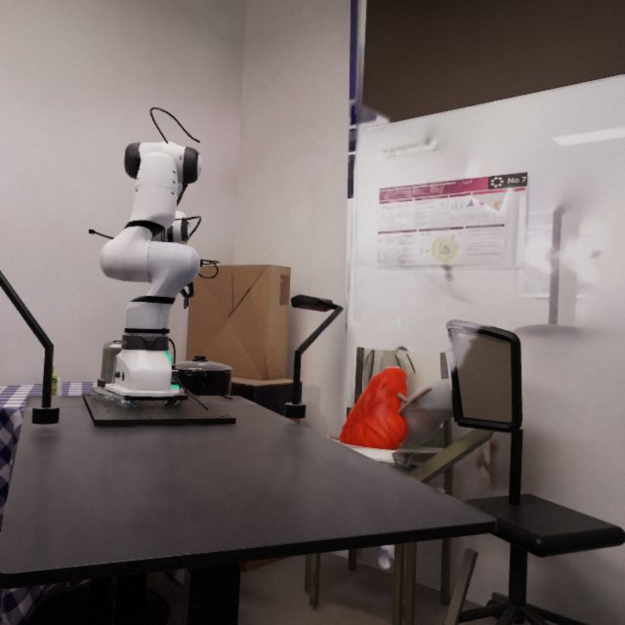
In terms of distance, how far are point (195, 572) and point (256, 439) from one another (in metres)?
0.351

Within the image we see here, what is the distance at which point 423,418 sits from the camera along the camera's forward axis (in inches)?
90.64

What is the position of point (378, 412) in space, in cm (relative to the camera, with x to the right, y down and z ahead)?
(24.9, 37.9, 231.4)

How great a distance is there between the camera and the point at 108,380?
7.216 ft

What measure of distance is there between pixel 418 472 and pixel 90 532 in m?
1.618

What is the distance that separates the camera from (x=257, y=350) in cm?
286.6

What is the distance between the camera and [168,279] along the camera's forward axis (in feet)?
5.128

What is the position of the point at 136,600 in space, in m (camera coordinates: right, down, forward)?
(-0.480, 0.783, 1.665)

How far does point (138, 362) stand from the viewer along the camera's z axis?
4.913 ft

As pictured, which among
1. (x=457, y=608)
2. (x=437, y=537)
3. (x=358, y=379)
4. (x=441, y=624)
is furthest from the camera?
(x=358, y=379)

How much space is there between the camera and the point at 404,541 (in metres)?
0.744

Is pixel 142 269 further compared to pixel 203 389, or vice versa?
pixel 203 389

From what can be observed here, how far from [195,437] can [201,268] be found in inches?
76.65

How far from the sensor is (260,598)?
240.7cm

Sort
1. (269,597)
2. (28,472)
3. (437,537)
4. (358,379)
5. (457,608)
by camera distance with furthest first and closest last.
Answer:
(358,379)
(269,597)
(457,608)
(28,472)
(437,537)

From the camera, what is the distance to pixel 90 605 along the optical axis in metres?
2.161

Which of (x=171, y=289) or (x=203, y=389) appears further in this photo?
(x=203, y=389)

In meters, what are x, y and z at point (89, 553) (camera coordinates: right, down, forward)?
(-0.228, 0.246, 0.625)

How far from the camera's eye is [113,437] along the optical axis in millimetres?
1182

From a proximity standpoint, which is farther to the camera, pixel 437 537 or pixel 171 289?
pixel 171 289

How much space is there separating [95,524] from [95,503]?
8.2 cm

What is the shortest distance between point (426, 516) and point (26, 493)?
52.9cm

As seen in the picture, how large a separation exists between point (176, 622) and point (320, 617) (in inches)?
20.66
